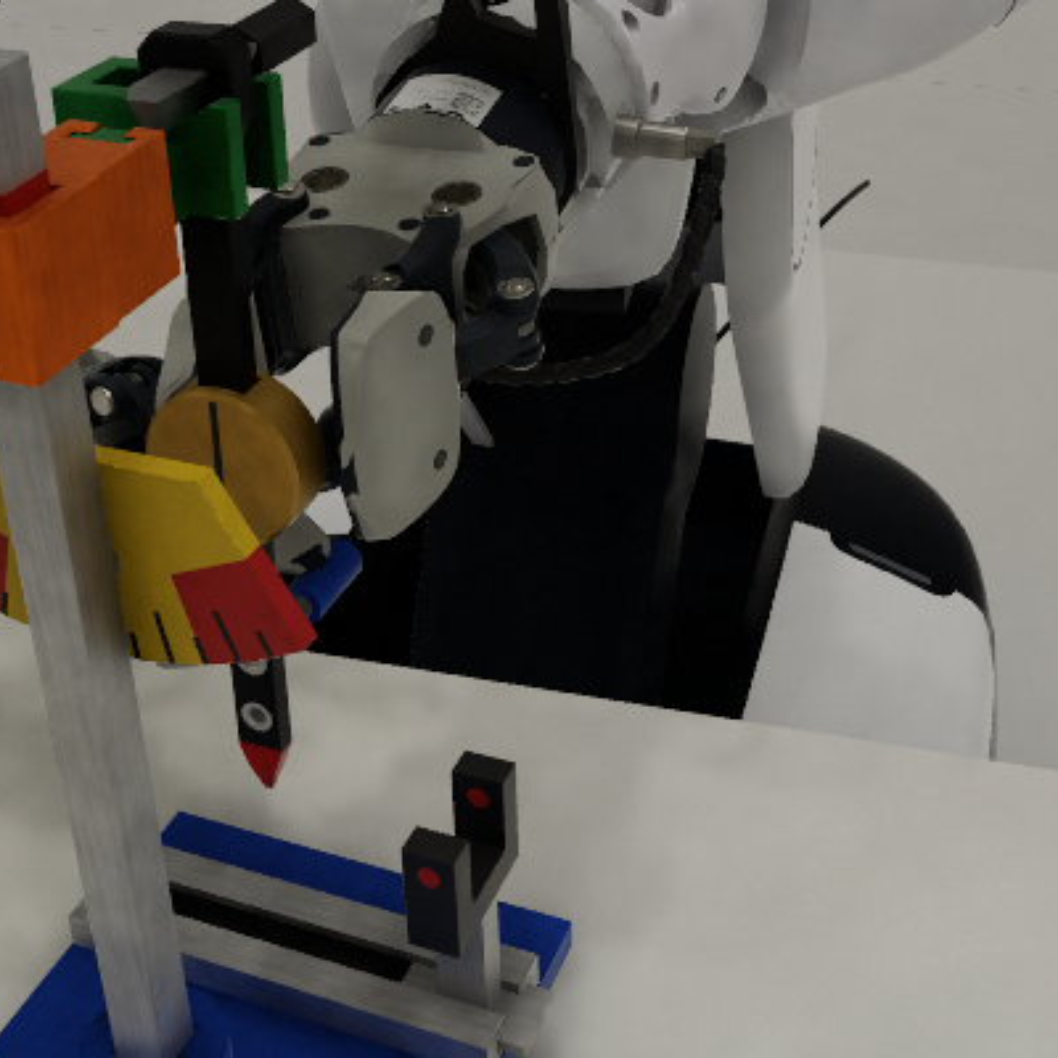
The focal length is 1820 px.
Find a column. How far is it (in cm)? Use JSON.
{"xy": [99, 776], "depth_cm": 38.4}
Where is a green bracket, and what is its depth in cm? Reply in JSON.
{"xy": [204, 154], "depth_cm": 36.9}
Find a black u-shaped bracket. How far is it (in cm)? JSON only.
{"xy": [461, 937], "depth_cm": 44.8}
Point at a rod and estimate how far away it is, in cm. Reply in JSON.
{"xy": [207, 268], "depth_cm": 39.5}
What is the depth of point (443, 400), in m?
0.437
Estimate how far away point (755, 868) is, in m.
0.546
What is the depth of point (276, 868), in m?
0.543
